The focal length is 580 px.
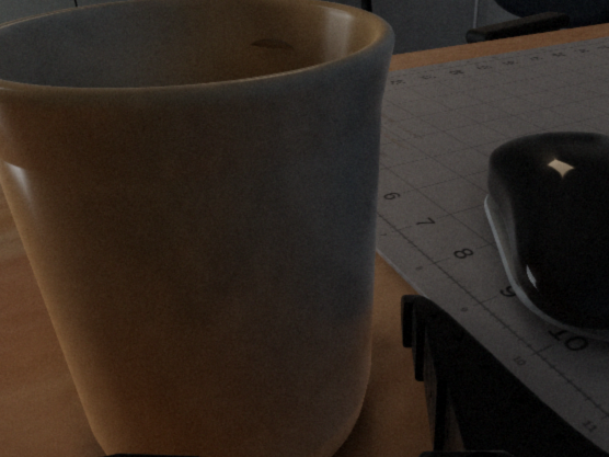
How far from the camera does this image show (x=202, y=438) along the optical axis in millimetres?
117

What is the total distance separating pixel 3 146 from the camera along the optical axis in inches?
3.59

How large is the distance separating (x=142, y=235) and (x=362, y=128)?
40mm

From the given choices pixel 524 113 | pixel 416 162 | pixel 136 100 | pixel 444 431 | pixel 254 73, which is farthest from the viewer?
pixel 524 113

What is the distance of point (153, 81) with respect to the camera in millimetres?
146

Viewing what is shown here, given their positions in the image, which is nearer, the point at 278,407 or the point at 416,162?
the point at 278,407

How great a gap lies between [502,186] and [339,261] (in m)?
0.118

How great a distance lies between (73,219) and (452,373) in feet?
0.219

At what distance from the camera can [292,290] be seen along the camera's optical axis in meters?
0.104

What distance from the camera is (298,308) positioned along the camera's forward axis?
0.107 m

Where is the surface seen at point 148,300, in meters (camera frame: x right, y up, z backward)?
(-0.025, -0.012, -0.099)

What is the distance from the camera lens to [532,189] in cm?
18.6

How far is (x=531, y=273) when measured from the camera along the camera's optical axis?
0.168 metres

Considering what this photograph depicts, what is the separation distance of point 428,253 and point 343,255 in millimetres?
106

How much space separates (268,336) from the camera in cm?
10.6

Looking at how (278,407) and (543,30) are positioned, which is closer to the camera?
(278,407)

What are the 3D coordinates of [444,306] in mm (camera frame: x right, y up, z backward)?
(45, -25, -182)

